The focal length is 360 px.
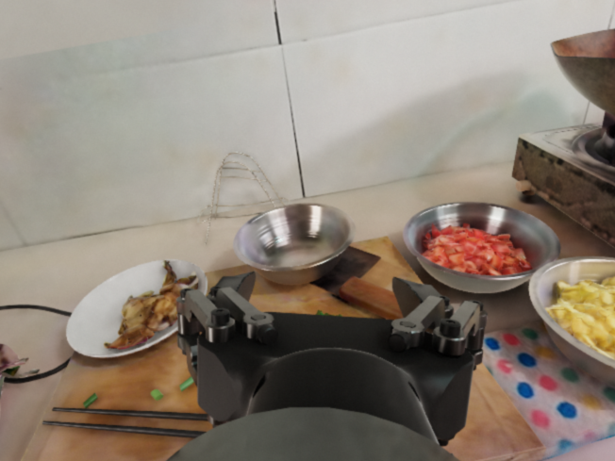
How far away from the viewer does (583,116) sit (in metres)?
0.769

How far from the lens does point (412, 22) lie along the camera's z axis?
0.632 metres

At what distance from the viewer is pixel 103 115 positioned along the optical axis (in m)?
0.635

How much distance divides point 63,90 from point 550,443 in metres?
0.807

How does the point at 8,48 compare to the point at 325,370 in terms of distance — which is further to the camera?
the point at 8,48

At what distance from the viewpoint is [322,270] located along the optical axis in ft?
1.480

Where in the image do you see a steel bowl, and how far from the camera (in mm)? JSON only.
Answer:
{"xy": [307, 238], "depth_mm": 560}

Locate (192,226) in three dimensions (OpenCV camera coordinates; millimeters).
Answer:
(-234, -8, 726)

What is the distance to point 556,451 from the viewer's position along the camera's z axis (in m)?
0.310

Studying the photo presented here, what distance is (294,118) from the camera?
68.7 centimetres

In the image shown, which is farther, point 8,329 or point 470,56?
point 470,56

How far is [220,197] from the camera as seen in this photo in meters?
0.748

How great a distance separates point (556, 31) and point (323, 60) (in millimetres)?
427

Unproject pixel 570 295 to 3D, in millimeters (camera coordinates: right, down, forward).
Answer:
(281, 70, 403)

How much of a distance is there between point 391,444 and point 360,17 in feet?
2.279

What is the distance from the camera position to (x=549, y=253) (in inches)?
17.94

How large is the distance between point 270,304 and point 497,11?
2.079ft

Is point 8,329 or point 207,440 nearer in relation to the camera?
point 207,440
